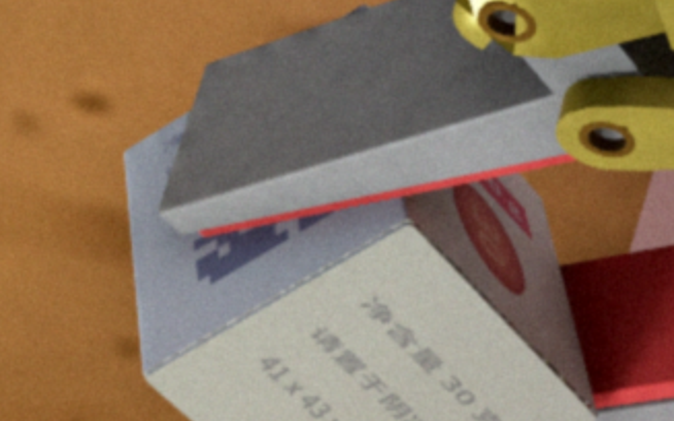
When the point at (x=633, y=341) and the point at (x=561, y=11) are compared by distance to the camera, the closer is the point at (x=561, y=11).
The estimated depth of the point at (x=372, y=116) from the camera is 0.296 metres.
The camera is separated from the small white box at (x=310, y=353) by 0.309 metres.
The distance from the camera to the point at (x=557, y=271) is 0.340 metres.
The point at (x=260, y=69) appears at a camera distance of 0.318 metres.
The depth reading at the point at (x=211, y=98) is 0.321 metres.
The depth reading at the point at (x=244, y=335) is 0.306 metres.
